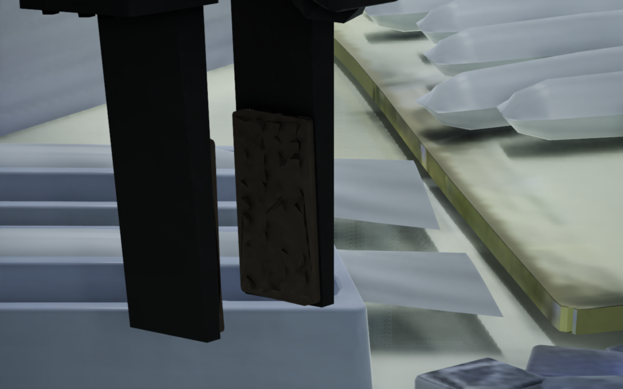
Q: Work out how far the point at (153, 305) is from the camera's viewpoint.
1: 26.3 cm
2: 54.7 cm
3: 18.3 cm
4: 38.0 cm
A: 2
Q: What depth does the camera see the blue-grey block at (588, 362) at?
1: 116.8 cm
2: 36.5 cm
3: 208.8 cm
4: 65.3 cm
A: 4
Q: The point at (75, 336) is it farther from camera than the point at (519, 156)?
1: No
2: Yes
A: 1
Q: For my depth test, please say which of the point at (33, 97) and the point at (321, 303) is the farther object.
1: the point at (33, 97)
2: the point at (321, 303)
A: 1
Q: What's the depth of the point at (469, 9) in this frame?
1: 203.6 cm
2: 108.8 cm
A: 2
Q: Distance of the point at (465, 35) from the lens?
1: 102.1 cm
2: 214.5 cm
3: 450.7 cm
4: 48.6 cm
A: 1
